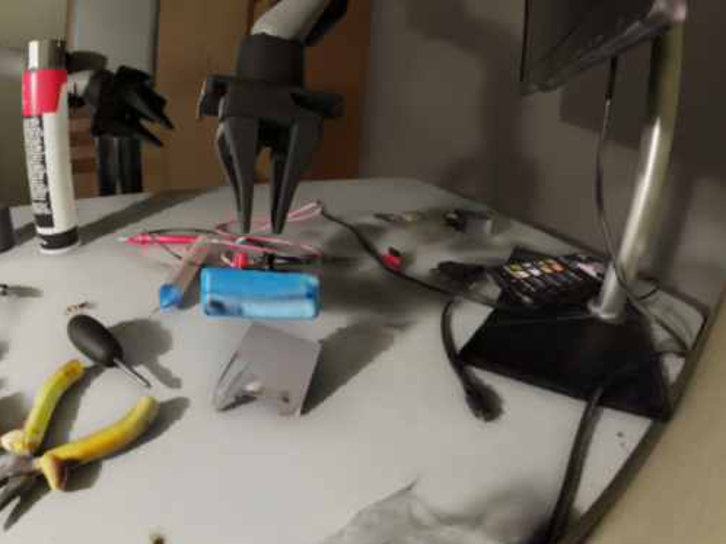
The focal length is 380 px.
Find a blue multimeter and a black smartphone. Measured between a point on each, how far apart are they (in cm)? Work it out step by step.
Blue multimeter: at (229, 293), depth ≈ 19.7 cm
Black smartphone: at (566, 274), depth ≈ 34.3 cm
Difference in the image plane ≈ 30.7 cm
Depth difference = 34.3 - 19.7 = 14.6 cm
Distance = √(difference in the image plane² + depth difference²) = √(30.7² + 14.6²) = 34.0 cm
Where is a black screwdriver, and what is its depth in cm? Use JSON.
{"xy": [88, 333], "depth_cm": 21.1}
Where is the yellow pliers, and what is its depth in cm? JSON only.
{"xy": [53, 465], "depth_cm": 12.6}
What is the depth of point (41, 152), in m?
0.313
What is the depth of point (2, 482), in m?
0.109
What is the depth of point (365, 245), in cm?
43.9
